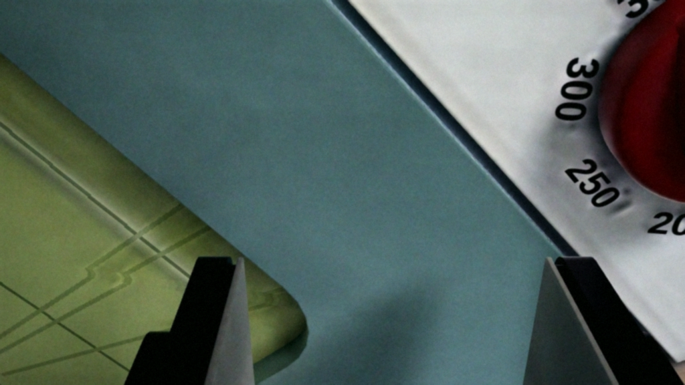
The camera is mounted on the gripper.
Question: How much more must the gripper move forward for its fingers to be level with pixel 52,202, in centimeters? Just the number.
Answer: 4.1

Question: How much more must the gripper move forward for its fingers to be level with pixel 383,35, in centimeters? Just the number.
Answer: 1.7

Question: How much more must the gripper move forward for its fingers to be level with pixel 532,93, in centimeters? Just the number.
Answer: 1.5

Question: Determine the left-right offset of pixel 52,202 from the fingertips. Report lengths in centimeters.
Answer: left 7.8

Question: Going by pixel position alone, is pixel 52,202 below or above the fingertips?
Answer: above

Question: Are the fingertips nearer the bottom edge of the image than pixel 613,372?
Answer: no

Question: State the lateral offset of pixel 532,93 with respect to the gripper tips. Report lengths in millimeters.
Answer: right 25

